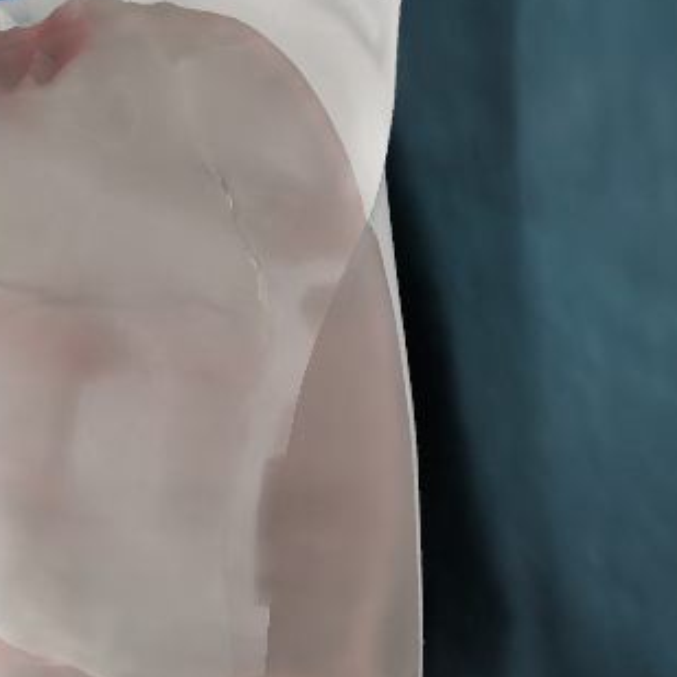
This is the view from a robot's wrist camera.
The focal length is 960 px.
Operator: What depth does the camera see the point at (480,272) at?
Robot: About 119 millimetres.
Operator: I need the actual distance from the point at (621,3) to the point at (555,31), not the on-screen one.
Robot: Around 9 millimetres, point to point.
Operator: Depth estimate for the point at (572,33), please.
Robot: Around 91 millimetres.
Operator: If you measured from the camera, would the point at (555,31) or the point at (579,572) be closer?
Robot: The point at (555,31).
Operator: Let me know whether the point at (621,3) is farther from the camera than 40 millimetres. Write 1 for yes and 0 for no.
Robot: 1
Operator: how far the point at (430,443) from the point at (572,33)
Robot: I get 73 millimetres.
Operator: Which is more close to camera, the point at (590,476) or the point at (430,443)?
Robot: The point at (590,476) is the nearer one.
